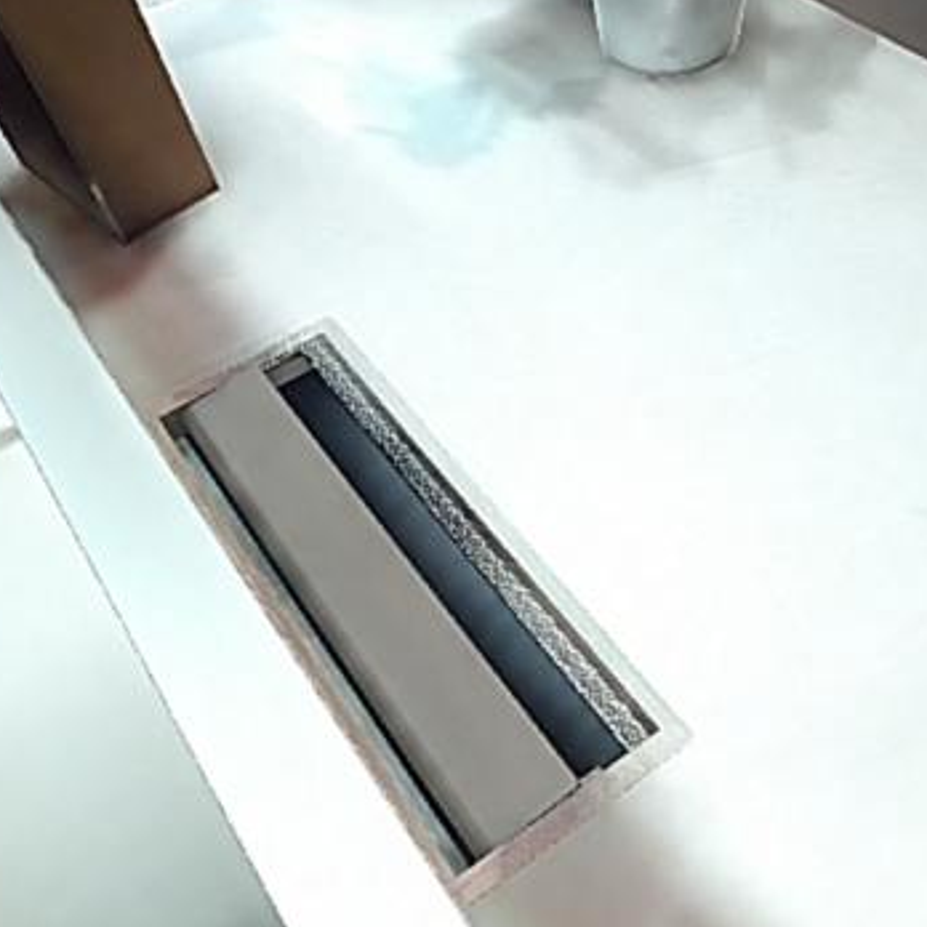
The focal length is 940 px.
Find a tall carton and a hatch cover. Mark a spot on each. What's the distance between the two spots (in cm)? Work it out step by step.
Tall carton: at (11, 25), depth ≈ 58.2 cm
Hatch cover: at (243, 427), depth ≈ 60.7 cm
Difference across the image ≈ 28.1 cm
Depth difference = 60.7 - 58.2 = 2.5 cm
Distance = √(difference across the image² + depth difference²) = √(28.1² + 2.5²) = 28.2 cm
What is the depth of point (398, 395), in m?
0.612
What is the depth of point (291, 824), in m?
0.111
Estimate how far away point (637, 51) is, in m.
0.775
